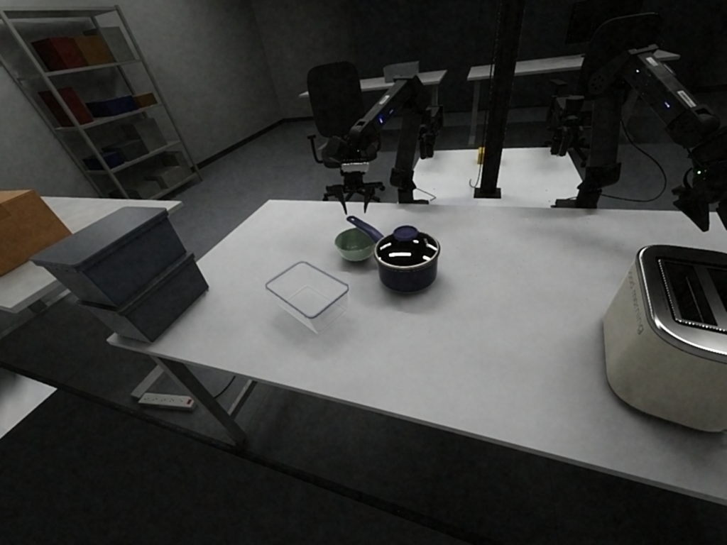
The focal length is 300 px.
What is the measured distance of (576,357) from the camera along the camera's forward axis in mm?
578

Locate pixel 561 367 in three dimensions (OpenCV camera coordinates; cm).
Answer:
(37.7, 18.1, 56.6)

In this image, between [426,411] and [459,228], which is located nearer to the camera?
[426,411]

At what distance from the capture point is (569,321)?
0.644 m

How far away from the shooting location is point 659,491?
977 millimetres

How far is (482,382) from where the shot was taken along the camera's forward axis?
1.848 feet

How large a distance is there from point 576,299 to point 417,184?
83.5 cm

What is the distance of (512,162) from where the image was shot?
1384 mm

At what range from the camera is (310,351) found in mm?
673

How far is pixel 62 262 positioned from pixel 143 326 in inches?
8.29

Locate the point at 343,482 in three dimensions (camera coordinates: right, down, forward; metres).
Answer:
(-0.076, 0.787, 1.116)

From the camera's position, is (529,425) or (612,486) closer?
(529,425)

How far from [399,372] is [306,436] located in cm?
88.1

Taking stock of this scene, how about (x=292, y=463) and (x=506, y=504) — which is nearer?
(x=506, y=504)

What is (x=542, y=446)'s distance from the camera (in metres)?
0.471

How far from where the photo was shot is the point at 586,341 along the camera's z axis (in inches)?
23.65

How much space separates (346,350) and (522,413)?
35.2 cm

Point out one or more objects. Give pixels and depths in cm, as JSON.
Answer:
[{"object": "storage box", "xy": [181, 280], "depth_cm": 80.9}, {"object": "glass saucepan lid", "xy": [400, 246], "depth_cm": 75.4}]
